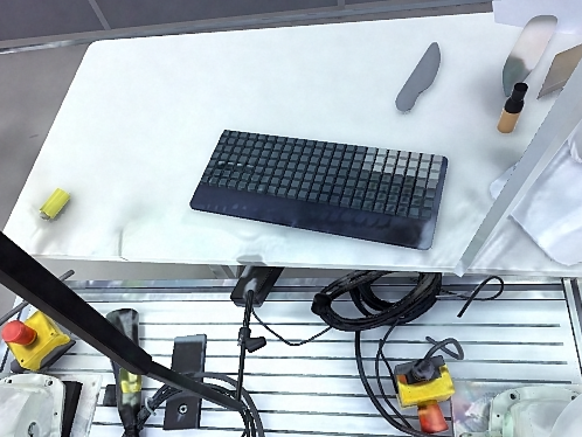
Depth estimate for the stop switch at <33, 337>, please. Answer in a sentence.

That's 73.2 centimeters.

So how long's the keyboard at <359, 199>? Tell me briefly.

Looks like 42.1 centimeters.

